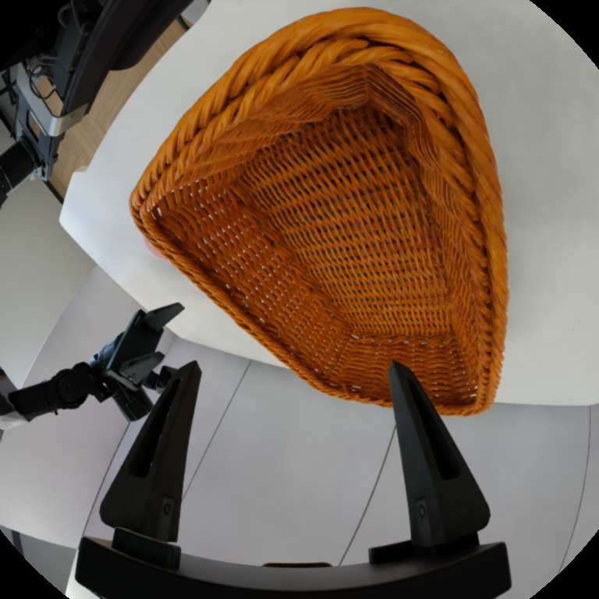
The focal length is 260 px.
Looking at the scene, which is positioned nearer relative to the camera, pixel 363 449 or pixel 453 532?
pixel 453 532

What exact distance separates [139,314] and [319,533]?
0.477 m

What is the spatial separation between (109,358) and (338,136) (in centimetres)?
37.0

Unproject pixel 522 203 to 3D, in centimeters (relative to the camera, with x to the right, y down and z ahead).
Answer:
(14.2, -6.1, 11.4)

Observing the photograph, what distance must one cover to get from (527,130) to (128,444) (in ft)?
3.519

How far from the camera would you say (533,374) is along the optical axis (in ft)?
0.792

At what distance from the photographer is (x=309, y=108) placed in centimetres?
9.4

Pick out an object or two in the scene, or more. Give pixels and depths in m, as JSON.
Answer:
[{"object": "orange-brown wicker basket", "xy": [437, 104], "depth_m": 0.045}]

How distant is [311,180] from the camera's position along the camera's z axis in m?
0.156

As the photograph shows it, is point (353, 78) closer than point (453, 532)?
No

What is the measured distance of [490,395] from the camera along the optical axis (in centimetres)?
14.9

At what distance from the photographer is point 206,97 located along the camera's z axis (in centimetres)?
6.4

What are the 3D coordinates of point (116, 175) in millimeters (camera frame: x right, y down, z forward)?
(-231, -156, 246)

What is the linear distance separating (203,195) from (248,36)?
11.4cm

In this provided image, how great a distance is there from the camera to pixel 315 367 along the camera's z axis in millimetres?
276

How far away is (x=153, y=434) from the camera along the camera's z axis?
7.4 cm

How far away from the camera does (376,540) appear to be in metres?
0.289

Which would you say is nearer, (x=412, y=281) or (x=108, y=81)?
(x=412, y=281)
